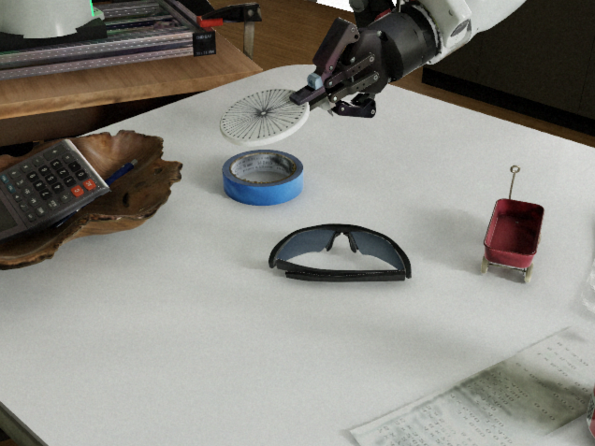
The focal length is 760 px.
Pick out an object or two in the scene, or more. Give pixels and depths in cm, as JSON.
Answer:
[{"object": "long receipt", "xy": [457, 438], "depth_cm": 56.1}, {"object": "black sunglasses", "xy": [378, 249], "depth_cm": 76.2}, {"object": "red toy wagon", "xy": [510, 222], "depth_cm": 77.9}, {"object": "blue tape roll", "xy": [237, 165], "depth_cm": 90.6}]

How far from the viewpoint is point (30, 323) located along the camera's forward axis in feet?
2.243

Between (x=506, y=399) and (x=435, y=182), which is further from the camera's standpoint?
(x=435, y=182)

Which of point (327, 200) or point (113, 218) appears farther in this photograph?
point (327, 200)

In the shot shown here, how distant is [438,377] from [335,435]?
10.7 centimetres

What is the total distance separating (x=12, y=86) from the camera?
1.142m

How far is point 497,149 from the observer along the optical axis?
0.986 metres

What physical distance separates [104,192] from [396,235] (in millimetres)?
315

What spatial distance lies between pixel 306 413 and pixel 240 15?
2.805 ft

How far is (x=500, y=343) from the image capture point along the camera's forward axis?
25.82 inches

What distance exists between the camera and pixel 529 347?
0.651 meters

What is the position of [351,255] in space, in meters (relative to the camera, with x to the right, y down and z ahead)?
(0.055, 0.034, 0.774)

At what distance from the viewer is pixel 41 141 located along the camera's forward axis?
1.182 metres

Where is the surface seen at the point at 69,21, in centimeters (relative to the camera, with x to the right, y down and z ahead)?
(-34.5, -30.6, 115.7)

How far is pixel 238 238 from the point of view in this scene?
80.2 centimetres

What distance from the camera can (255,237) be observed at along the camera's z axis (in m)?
0.804

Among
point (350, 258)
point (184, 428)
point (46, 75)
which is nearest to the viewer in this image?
point (184, 428)

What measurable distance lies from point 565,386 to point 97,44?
0.872 metres
